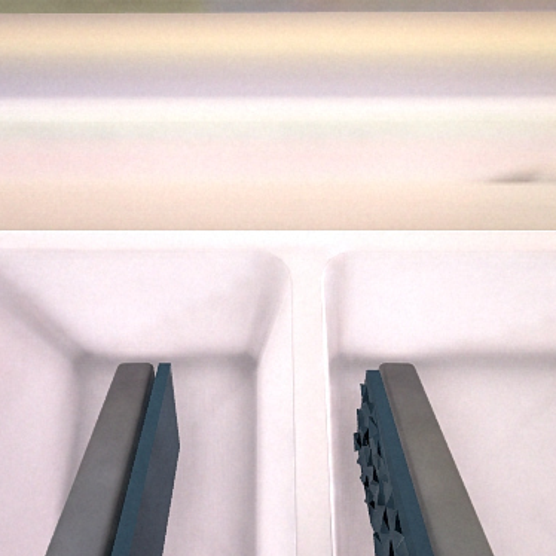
Q: How much farther forward along the gripper's pointing direction is the surface at (141, 286) than the fingertips?
A: The surface at (141, 286) is 1.3 centimeters ahead.
Q: How much farther forward along the gripper's pointing direction is the surface at (199, 278) than the fingertips?
A: The surface at (199, 278) is 1.2 centimeters ahead.
Q: How much farther forward along the gripper's pointing direction is the surface at (64, 366) than the fingertips?
A: The surface at (64, 366) is 2.3 centimeters ahead.
